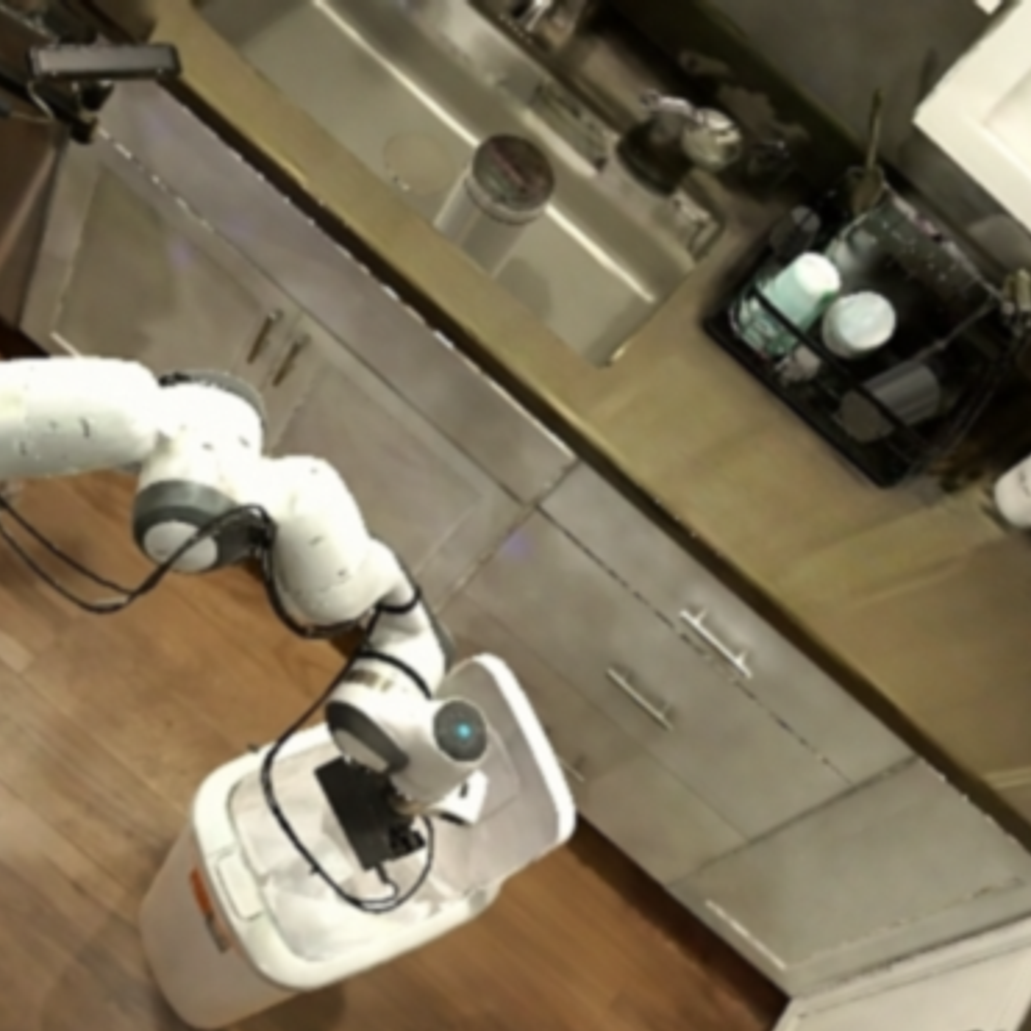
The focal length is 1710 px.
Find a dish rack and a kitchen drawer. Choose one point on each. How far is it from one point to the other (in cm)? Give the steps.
Dish rack: at (876, 407), depth ≈ 225.0 cm
Kitchen drawer: at (654, 657), depth ≈ 244.8 cm
Gap across the image ≈ 43.3 cm
Depth gap = 244.8 - 225.0 = 19.8 cm
Straight-line distance = √(gap across the image² + depth gap²) = √(43.3² + 19.8²) = 47.6 cm
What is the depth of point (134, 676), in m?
2.830
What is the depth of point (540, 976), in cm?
289.0
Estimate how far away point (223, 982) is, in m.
2.337
